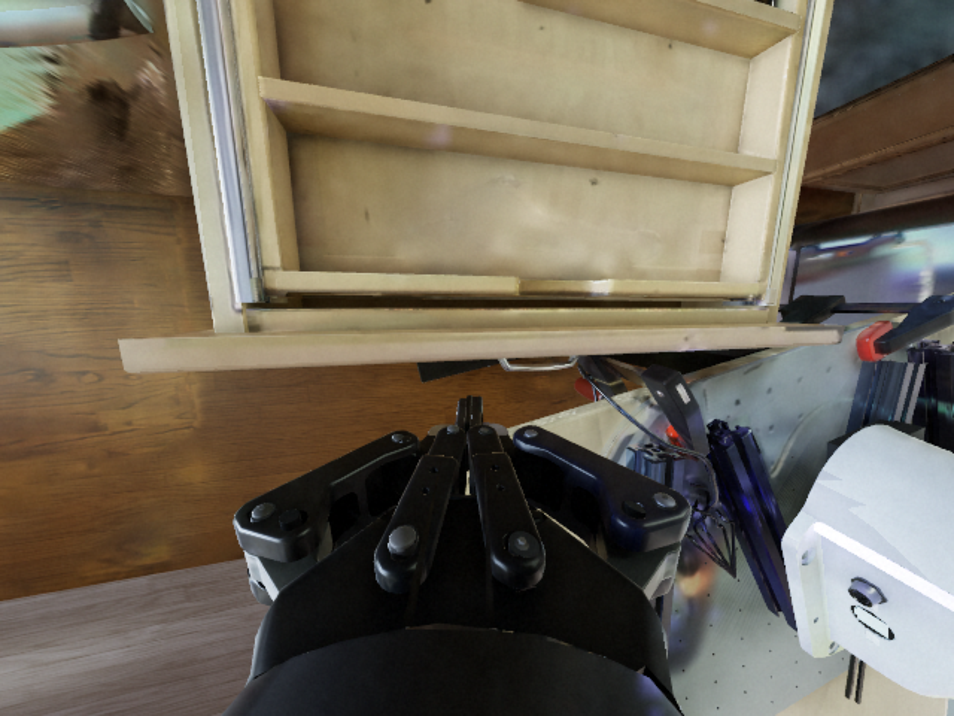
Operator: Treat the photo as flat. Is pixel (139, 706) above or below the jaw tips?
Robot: Below.
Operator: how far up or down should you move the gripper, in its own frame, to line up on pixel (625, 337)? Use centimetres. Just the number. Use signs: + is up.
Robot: 3.5
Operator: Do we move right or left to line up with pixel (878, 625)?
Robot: right
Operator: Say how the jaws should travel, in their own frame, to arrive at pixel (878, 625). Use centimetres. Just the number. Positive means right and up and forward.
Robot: 31.7, -18.8, 1.6
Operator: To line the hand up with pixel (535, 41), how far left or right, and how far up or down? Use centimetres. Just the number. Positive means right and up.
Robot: 4.6, 23.5
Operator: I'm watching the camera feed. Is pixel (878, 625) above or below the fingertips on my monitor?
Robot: Below.
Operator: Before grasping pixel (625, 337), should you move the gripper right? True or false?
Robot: True.
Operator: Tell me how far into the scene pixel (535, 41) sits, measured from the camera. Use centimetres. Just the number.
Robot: 21.6
